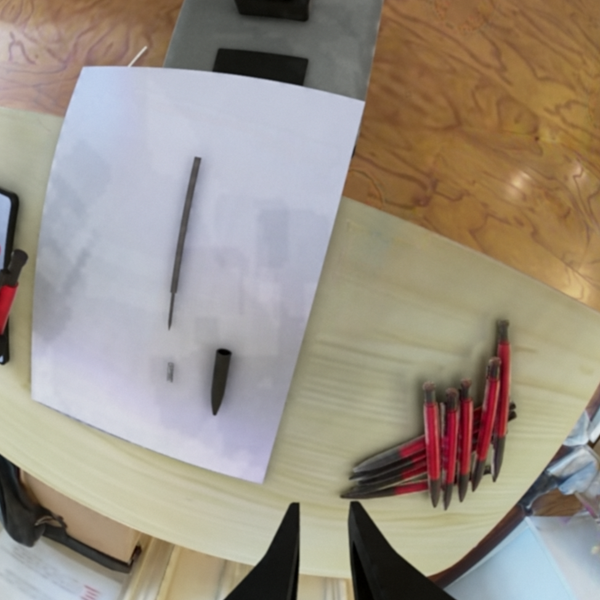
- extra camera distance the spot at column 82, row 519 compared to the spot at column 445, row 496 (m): 0.174
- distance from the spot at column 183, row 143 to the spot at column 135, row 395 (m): 0.184
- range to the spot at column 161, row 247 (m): 0.199
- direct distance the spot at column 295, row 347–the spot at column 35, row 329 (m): 0.213
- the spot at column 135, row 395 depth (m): 0.232
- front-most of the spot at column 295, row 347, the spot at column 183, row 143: spot at column 183, row 143
